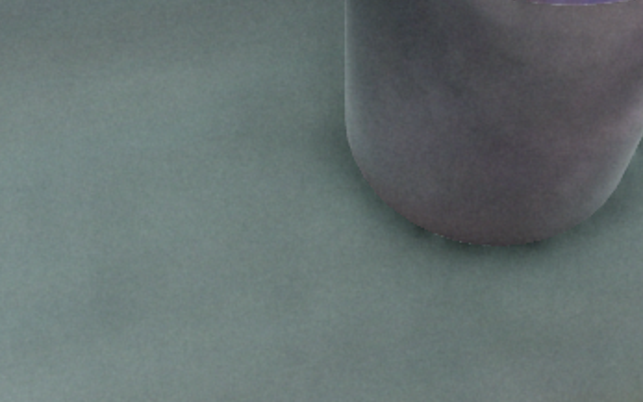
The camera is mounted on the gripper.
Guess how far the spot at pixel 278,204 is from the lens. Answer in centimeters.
25.2 centimetres.
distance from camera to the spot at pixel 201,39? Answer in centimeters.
27.5 centimetres.
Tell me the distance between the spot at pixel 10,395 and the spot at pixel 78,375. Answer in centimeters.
1.6 centimetres.
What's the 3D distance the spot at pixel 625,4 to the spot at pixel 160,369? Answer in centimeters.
13.1 centimetres.
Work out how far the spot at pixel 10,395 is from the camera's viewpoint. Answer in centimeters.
23.1 centimetres.
